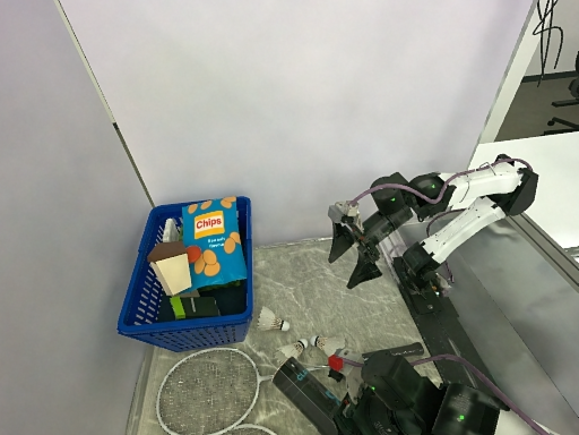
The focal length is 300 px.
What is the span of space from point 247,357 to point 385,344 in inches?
14.32

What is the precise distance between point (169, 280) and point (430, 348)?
67.2 cm

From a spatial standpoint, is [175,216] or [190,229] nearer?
[190,229]

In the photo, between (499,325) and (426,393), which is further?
(499,325)

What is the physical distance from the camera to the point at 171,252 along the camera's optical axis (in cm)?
69.1

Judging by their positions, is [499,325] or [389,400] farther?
[499,325]

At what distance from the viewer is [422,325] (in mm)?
833

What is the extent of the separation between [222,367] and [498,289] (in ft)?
2.693

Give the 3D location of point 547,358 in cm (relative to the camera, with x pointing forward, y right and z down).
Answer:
(75.3, 64.2, 35.0)

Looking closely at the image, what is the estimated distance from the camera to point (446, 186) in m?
0.599

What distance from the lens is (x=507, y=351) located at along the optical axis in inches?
30.23

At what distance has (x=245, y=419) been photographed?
2.278 ft

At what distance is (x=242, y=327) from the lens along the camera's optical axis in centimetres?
70.6

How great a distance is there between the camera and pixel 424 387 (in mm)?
412

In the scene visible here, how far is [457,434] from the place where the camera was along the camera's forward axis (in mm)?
350

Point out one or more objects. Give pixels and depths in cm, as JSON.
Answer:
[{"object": "blue chips bag", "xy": [221, 259], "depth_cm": 72.9}, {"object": "badminton racket", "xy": [222, 348], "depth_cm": 80.8}, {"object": "white shuttlecock", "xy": [264, 318], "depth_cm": 81.8}, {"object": "blue basket", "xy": [134, 298], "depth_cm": 70.6}]

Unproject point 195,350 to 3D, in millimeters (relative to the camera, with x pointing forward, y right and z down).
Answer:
(817, -255, 359)

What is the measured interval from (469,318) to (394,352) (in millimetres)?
255
